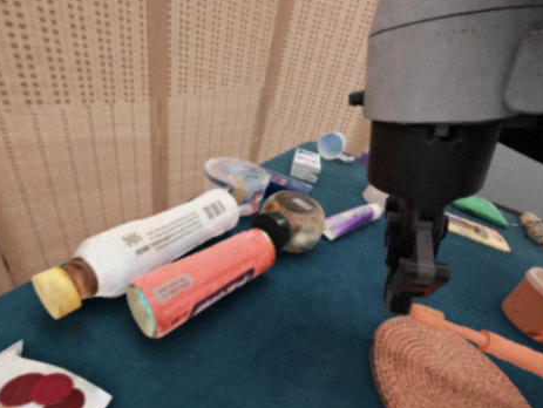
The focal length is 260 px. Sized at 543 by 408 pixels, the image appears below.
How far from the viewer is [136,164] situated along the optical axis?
37.52 inches

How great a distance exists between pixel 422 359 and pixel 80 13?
3.146 ft

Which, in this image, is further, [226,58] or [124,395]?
[226,58]

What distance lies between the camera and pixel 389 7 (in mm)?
138

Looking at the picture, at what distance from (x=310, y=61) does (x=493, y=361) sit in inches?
47.08

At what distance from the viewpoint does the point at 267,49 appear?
115.2cm

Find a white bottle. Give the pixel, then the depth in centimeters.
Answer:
(122,255), 22.8 centimeters

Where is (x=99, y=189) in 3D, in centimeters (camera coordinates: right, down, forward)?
(-57.2, -4.4, 86.6)

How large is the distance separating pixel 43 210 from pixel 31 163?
0.478ft

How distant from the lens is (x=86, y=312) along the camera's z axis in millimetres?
230

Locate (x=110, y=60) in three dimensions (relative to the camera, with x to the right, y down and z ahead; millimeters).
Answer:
(-447, -397, 746)

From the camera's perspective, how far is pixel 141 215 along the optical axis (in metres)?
1.07

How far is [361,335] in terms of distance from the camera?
275 millimetres

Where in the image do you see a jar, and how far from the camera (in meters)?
(299,215), 0.339 meters

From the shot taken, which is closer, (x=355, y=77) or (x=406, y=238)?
(x=406, y=238)

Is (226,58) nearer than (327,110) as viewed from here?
Yes

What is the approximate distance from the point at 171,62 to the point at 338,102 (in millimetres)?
713

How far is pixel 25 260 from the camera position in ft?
2.48

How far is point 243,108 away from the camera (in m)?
1.21

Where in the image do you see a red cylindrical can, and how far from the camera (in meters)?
(195, 290), 0.223 meters
